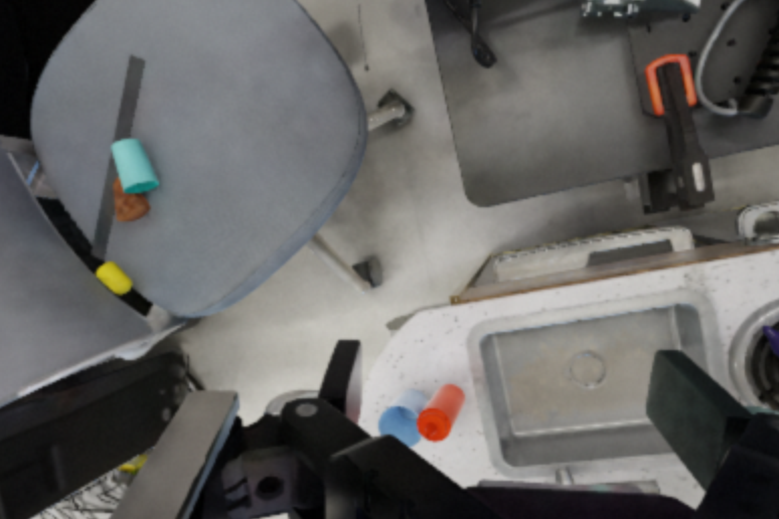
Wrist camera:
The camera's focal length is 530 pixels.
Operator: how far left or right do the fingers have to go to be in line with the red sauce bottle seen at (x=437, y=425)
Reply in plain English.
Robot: The left/right gap between the gripper fingers and the red sauce bottle measures 0.5 centimeters to the left.
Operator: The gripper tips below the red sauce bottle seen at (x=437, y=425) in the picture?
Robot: No.
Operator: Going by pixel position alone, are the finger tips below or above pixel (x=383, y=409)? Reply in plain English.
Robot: In the image, the finger tips are above pixel (x=383, y=409).
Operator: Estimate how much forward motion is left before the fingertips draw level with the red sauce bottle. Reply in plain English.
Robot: The approach-axis offset between the TCP and the red sauce bottle is 29.3 centimeters.
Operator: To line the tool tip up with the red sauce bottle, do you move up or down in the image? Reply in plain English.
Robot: For pointing at the red sauce bottle, the required shift in the wrist image is down.
